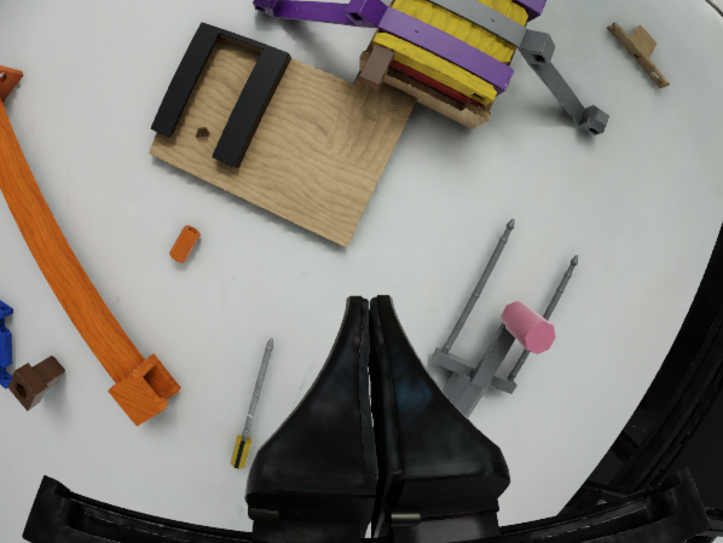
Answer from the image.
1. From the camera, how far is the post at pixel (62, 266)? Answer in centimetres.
The depth is 22.0 cm.
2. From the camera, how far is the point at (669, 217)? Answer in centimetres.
The depth is 24.2 cm.
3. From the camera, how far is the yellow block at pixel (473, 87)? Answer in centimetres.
The depth is 17.8 cm.
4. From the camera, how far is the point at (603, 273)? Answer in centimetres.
The depth is 25.1 cm.
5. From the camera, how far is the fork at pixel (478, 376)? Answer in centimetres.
The depth is 23.7 cm.
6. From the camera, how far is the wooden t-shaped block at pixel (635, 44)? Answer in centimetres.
The depth is 20.4 cm.
